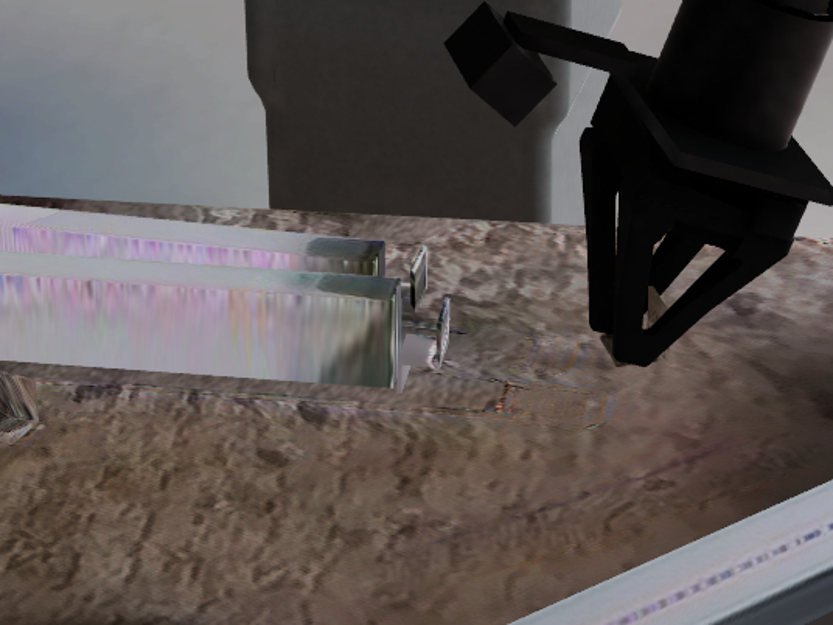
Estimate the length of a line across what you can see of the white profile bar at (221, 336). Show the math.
Physical span ≈ 4.9 cm
Opposite edges: (219, 376), (226, 265)
Apparent span = sqrt((226 - 219)^2 + (376 - 265)^2) = 111 px
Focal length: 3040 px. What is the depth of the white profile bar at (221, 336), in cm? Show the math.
Depth = focal length * physical span / apparent span = 3040 * 4.9 / 111 = 134.2 cm
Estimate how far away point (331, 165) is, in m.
1.702
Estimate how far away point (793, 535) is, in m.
1.081
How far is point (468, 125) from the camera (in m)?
1.670
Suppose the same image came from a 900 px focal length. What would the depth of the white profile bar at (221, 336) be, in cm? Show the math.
Depth = focal length * physical span / apparent span = 900 * 4.9 / 111 = 39.7 cm
